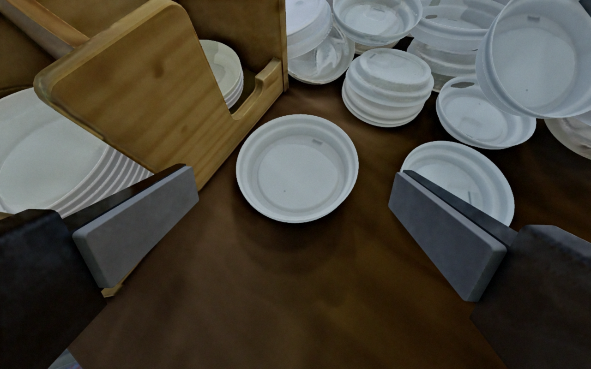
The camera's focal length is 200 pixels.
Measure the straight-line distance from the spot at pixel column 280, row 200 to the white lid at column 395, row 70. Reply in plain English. The segment joining the spot at pixel column 280, row 200 and the white lid at column 395, row 70 has a length of 16 cm.
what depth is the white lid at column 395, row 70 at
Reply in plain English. The camera is separated from the white lid at column 395, row 70 by 18 cm.
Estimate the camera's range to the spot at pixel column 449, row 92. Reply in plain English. Measured from the camera, the spot at pixel column 449, row 92 is 20 cm away.
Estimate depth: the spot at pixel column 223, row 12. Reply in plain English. As far as I can tell, the spot at pixel column 223, row 12 is 17 cm from the camera.
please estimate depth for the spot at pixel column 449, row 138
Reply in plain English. The depth at the spot at pixel column 449, row 138 is 19 cm.
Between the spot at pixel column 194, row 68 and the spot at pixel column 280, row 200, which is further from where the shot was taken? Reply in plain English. Of the spot at pixel column 280, row 200 and the spot at pixel column 194, row 68, the one with the larger depth is the spot at pixel column 280, row 200.
